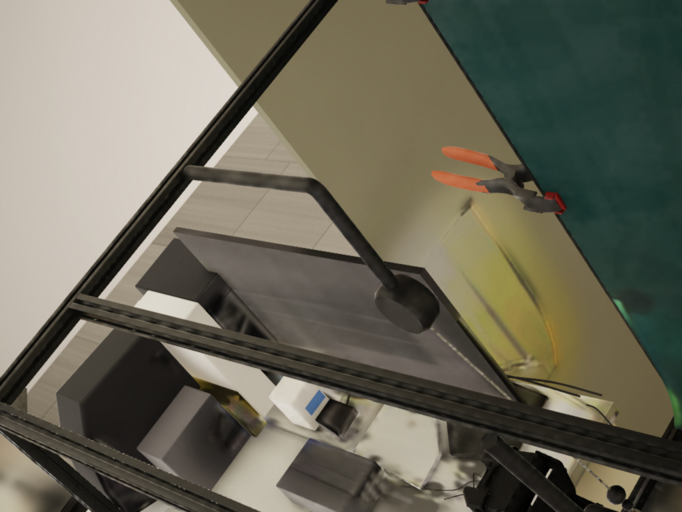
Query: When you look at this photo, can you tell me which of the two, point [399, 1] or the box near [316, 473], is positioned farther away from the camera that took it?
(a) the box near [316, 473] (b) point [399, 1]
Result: a
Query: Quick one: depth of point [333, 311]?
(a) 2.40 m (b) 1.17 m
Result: a
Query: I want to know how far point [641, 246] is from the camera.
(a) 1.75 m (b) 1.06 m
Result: a
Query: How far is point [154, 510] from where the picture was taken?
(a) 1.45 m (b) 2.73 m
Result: b
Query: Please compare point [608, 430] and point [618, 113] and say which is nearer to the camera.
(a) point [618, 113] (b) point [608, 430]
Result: b
